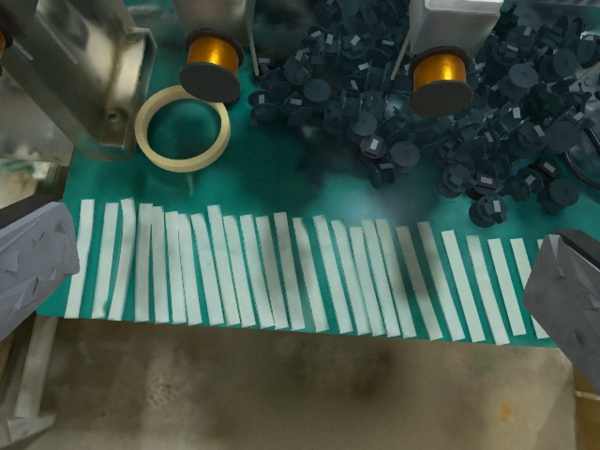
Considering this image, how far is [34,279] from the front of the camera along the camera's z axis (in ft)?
0.205

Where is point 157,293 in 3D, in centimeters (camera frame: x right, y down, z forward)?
(-14.1, 6.8, 37.7)

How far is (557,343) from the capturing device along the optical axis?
0.200ft

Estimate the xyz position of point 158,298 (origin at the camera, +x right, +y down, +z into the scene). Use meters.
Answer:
(-0.140, 0.073, 0.376)

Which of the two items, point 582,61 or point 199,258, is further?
point 582,61

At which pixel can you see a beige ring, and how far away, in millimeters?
(141,135), 412 millimeters

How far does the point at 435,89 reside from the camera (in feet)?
0.560

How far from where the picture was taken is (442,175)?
0.403 m

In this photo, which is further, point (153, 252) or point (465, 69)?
point (153, 252)

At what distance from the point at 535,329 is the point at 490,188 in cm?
14.7

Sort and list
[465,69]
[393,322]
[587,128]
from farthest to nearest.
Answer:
[587,128] → [393,322] → [465,69]

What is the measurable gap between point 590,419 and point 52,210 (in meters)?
1.367

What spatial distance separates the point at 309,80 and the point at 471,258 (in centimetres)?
26.1

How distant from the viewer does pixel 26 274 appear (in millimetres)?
61

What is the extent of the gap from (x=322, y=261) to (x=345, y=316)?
5.9cm

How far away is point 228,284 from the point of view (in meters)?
0.382

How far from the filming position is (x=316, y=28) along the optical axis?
44.5 centimetres

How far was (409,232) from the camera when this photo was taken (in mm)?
402
